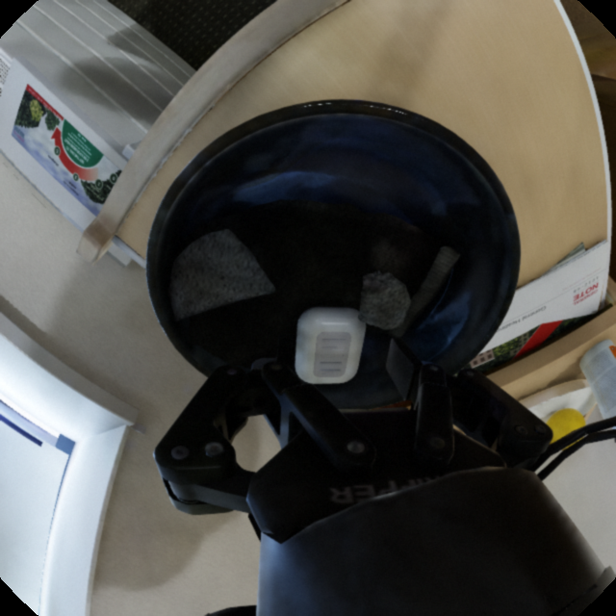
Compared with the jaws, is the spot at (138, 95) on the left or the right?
In this image, the spot at (138, 95) sits on the gripper's left.
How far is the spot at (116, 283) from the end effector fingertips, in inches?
The spot at (116, 283) is located 11.1 in from the end effector's fingertips.
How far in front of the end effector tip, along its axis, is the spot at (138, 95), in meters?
The gripper's remaining advance to be level with the spot at (138, 95) is 0.185 m.
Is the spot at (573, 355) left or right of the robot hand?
In the photo, the spot at (573, 355) is found to the right of the gripper.
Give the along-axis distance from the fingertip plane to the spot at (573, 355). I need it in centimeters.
The remaining forward travel before the fingers are even with the spot at (573, 355) is 0.6 cm.
